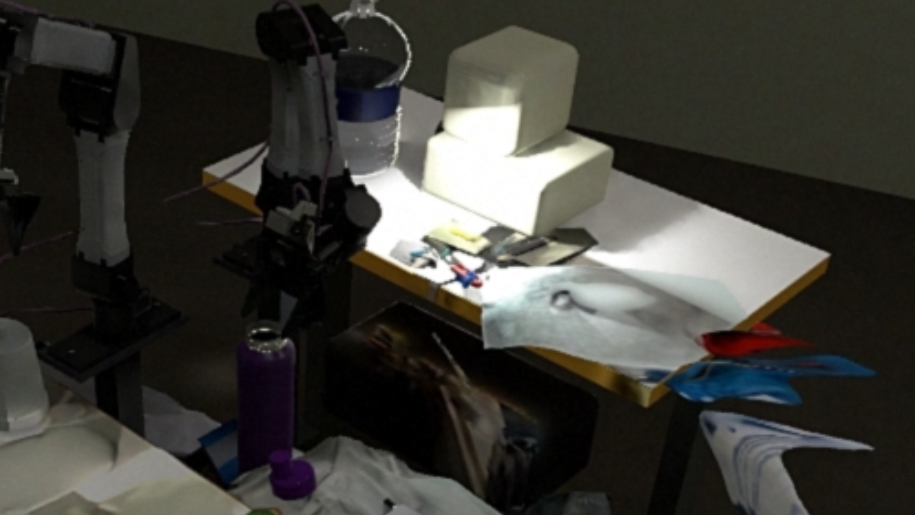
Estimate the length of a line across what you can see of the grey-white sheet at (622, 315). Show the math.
Physical size ≈ 40.0 cm
Edge pixels: (482, 306), (739, 323)
Size in pixels = sqrt((739 - 482)^2 + (323 - 306)^2) = 258 px
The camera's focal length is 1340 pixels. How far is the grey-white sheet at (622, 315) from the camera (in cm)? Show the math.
Distance from the camera = focal length * physical size / size in pixels = 1340 * 40.0 / 258 = 207.8 cm
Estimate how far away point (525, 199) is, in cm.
226.6
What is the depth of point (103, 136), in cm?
178.6
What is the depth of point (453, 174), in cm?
235.4
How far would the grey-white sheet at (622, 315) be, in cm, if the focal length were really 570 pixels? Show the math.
Distance from the camera = focal length * physical size / size in pixels = 570 * 40.0 / 258 = 88.4 cm
